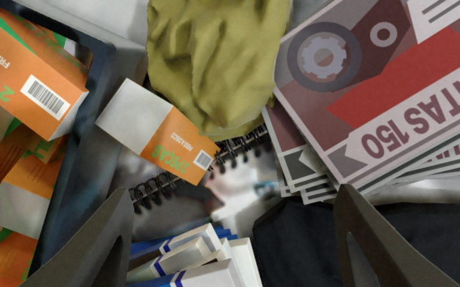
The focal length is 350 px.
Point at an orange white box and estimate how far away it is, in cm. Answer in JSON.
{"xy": [148, 133], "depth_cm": 24.8}
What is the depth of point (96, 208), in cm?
37.7
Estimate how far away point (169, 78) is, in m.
0.28
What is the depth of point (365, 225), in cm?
9.4
